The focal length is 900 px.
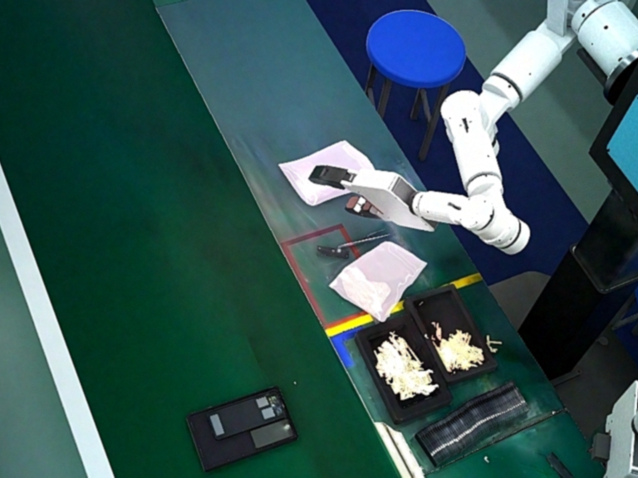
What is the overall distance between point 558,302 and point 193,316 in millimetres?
894

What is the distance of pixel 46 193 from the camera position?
203.0 cm

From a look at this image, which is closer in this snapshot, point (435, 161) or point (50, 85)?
point (50, 85)

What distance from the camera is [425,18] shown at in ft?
9.542

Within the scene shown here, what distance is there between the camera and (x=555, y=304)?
2.194m

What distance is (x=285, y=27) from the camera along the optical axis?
94.53 inches

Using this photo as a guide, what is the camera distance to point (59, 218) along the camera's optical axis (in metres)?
1.998

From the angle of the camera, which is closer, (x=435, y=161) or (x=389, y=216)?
(x=389, y=216)

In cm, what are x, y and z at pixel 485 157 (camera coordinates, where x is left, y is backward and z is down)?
(-31.5, -168.7, -15.5)

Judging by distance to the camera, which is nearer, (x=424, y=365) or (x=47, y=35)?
(x=424, y=365)

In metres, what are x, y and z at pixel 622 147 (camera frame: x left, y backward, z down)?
(-0.603, -1.762, -0.183)

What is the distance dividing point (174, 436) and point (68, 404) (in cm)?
21.4

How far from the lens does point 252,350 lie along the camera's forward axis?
6.141 ft

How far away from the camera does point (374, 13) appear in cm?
356.9

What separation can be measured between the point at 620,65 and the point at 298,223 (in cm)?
77.6

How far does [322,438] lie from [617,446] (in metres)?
0.609

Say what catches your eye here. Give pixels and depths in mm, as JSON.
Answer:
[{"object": "blue stool", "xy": [434, 41], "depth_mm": 2855}, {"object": "open phone", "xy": [238, 417], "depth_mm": 1773}, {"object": "black tray", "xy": [413, 411], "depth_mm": 1802}]

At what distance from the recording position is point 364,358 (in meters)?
1.873
